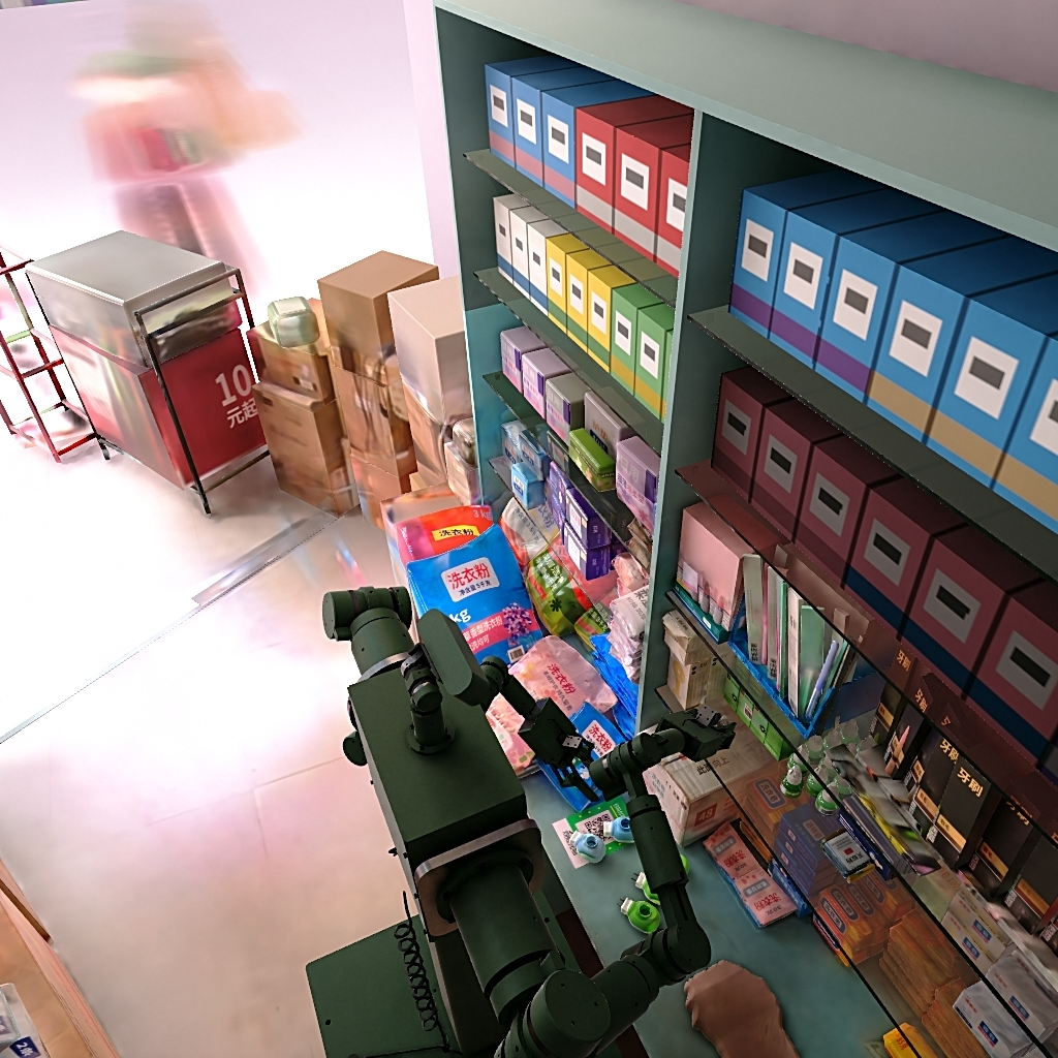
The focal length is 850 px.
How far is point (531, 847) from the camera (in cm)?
118.4
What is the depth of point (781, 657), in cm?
142.7
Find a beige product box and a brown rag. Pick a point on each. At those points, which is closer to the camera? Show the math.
Beige product box: at (685, 689), depth ≈ 177.7 cm
Brown rag: at (755, 1015), depth ≈ 158.1 cm
Compare the depths: 158.1 < 177.7
Closer to the camera: brown rag
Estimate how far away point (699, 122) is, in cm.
113.2
